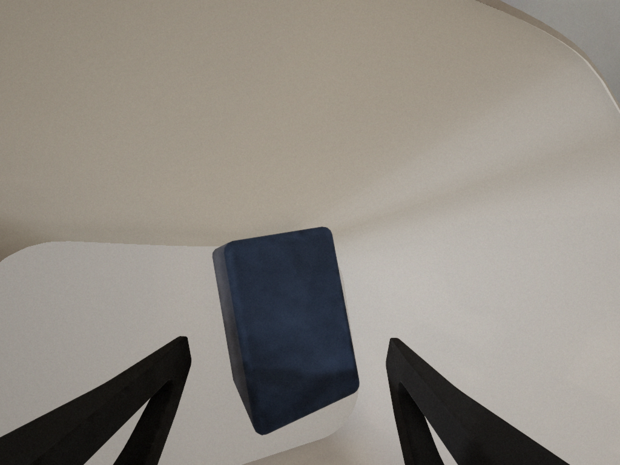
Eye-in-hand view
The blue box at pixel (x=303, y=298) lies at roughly 10.8 cm from the camera.
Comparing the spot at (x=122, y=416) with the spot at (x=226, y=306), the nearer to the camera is the spot at (x=122, y=416).
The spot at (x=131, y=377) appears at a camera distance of 7.7 cm.
